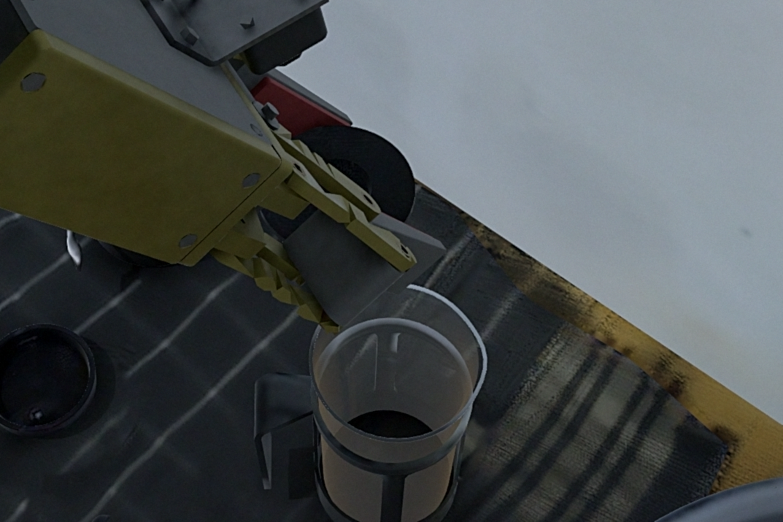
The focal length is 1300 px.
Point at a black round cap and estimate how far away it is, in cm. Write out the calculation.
Location: (35, 372)
Edges: (0, 340), (78, 419)
Span in pixels = sqrt((78 - 0)^2 + (419 - 340)^2) = 111 px
Real span ≈ 6.1 cm
Distance from the camera = focal length * real span / span in pixels = 1300 * 6.1 / 111 = 71.4 cm
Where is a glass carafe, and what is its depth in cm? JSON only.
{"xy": [371, 383], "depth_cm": 63.9}
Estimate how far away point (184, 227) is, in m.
0.32
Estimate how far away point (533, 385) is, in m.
0.68
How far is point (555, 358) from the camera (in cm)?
69.3
